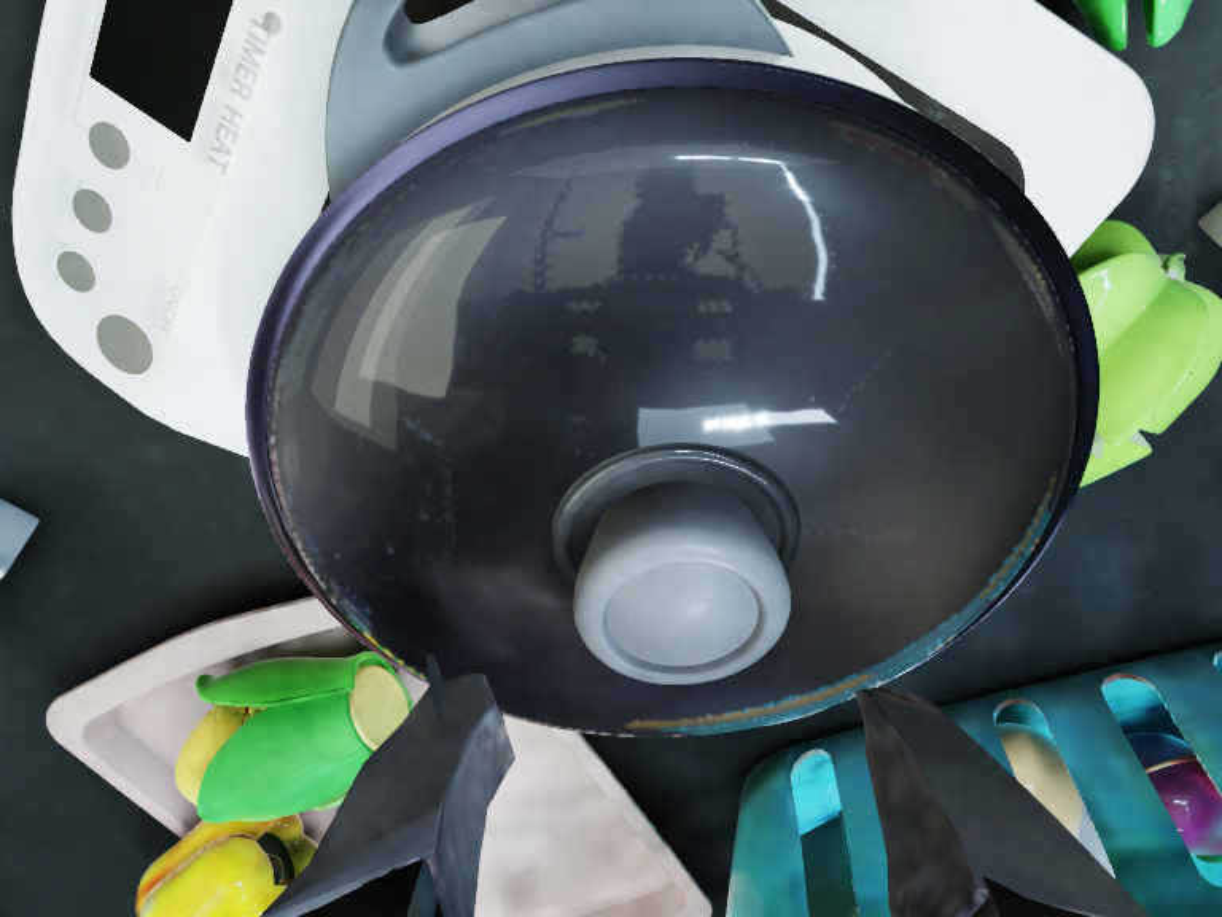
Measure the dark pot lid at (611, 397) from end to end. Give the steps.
True size ≈ 11.1 cm
Edges: (245, 397), (1099, 397)
Apparent size = 1099 − 245 = 854 px
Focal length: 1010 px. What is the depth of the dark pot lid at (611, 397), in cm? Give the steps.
Distance = focal length × true size ÷ apparent size = 1010 × 11.1 ÷ 854 = 13.1 cm
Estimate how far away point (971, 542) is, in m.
0.140
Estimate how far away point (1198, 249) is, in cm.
22.8
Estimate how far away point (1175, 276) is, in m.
0.202
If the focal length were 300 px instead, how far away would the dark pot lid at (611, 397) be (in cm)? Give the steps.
Distance = focal length × true size ÷ apparent size = 300 × 11.1 ÷ 854 = 3.9 cm
